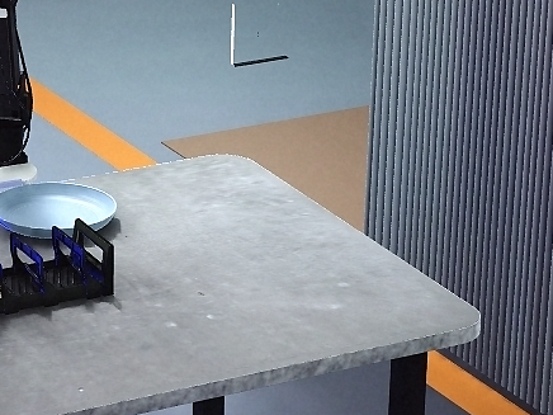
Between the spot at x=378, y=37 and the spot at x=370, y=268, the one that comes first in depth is the spot at x=370, y=268.
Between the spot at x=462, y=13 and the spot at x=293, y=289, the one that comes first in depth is the spot at x=293, y=289.
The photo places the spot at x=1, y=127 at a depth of 4.99m.
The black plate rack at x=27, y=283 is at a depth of 4.55m.
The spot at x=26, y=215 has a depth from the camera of 4.81m.
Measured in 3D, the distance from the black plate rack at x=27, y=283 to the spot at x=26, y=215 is 0.28m.
